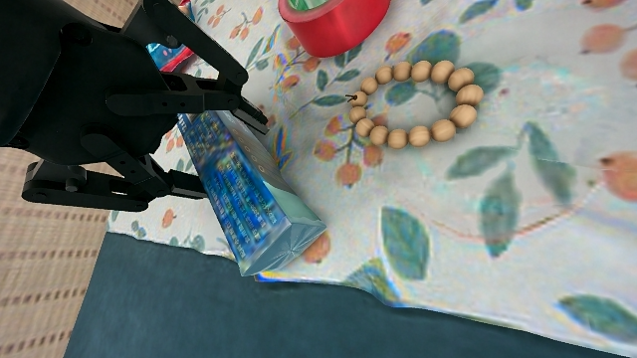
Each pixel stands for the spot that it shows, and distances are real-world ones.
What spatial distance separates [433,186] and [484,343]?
0.286 feet

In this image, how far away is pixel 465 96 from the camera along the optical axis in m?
0.134

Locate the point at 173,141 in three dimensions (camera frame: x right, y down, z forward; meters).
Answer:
(-0.227, -0.059, 0.329)

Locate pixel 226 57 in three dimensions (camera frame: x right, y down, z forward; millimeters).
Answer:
(-56, -74, 127)

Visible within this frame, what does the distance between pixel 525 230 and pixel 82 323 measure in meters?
0.550

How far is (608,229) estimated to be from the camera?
0.330 ft

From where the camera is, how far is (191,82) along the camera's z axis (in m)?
0.138

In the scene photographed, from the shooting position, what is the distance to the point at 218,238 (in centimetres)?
22.3

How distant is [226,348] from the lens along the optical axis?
186 mm

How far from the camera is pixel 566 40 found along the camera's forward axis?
12.7 centimetres

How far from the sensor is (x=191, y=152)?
0.655ft

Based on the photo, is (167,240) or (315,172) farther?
(167,240)

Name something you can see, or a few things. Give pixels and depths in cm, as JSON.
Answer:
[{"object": "blue cookie box", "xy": [218, 141], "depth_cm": 18.4}, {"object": "wooden bead bracelet", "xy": [470, 92], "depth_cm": 13.2}]

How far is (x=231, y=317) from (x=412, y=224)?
0.591ft

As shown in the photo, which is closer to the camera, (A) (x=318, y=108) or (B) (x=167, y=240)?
(A) (x=318, y=108)

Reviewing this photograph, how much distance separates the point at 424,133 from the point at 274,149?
5.54 inches

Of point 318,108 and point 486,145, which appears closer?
point 486,145

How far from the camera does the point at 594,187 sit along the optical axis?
107 millimetres
